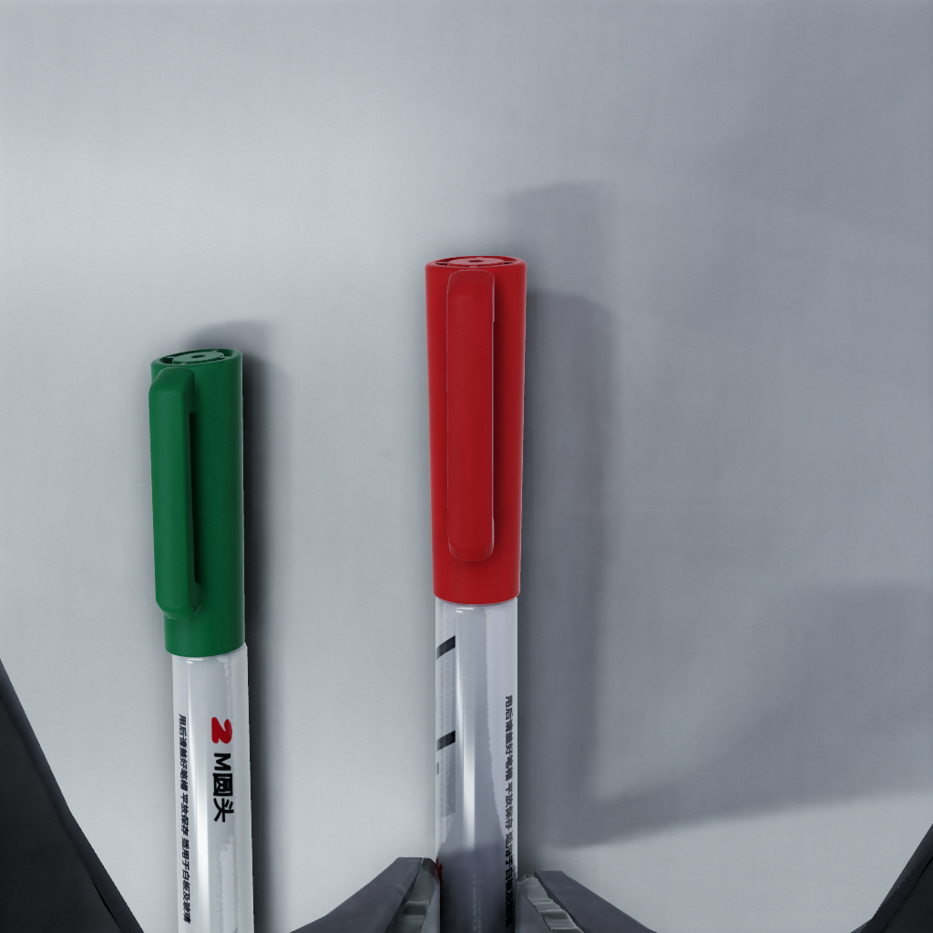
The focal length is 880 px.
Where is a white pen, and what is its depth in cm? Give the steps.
Pixel: (462, 665)
Edges: (435, 764), (517, 764)
Size in the image = 517 - 435 = 82 px
True size ≈ 1.0 cm
Depth = focal length * true size / size in the image = 880 * 1.0 / 82 = 10.7 cm
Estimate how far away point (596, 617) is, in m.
0.128
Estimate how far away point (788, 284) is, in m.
0.122
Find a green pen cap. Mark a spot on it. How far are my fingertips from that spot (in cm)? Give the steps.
Where the fingertips would meet: at (476, 850), depth ≈ 11.5 cm
Green pen cap: at (181, 462), depth ≈ 11.3 cm
Forward = object depth - fingertip depth = 11.3 - 11.5 = -0.2 cm
Right of the fingertips ≈ -3.8 cm
Down from the fingertips ≈ -5.0 cm
Distance = sqrt(forward^2 + right^2 + down^2) = sqrt((-0.2)^2 + (-3.8)^2 + (-5.0)^2) = 6.3 cm
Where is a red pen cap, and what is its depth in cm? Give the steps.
Pixel: (472, 560)
Edges: (475, 256), (475, 604)
Size in the image = 604 - 256 = 348 px
True size ≈ 4.0 cm
Depth = focal length * true size / size in the image = 880 * 4.0 / 348 = 10.1 cm
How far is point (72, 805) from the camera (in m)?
0.134
